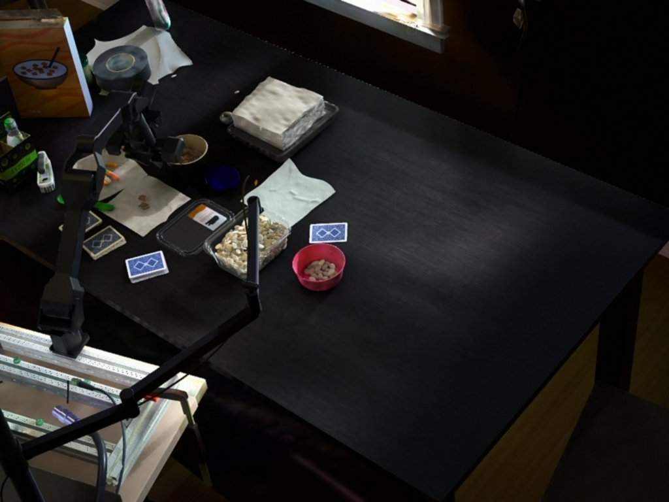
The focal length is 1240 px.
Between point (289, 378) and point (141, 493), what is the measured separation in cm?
39.1

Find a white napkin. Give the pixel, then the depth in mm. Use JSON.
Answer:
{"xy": [157, 195], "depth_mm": 3074}

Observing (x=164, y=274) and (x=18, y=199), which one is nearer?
(x=164, y=274)

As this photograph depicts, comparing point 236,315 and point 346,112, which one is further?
point 346,112

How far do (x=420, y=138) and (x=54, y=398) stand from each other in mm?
1117

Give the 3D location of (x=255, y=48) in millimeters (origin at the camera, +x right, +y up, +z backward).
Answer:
(-221, 564, -3473)

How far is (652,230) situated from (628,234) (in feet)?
0.18

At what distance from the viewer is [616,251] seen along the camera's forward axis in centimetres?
280.1

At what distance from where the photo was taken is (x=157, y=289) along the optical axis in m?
2.85

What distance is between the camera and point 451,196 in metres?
2.98

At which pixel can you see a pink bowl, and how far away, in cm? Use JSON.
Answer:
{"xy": [311, 250], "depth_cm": 284.3}

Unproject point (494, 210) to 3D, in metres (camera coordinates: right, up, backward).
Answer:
(0.376, 0.096, -2.932)

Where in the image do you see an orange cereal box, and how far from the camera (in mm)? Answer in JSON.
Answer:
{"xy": [51, 76], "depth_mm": 3234}

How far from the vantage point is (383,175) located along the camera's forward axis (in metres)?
3.05

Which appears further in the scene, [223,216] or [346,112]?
[346,112]

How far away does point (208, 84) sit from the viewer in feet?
11.08

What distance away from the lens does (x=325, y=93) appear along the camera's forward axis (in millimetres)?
3301

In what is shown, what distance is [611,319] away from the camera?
3055 millimetres

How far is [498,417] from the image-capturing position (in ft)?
8.23

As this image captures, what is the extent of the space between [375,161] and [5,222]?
3.027ft
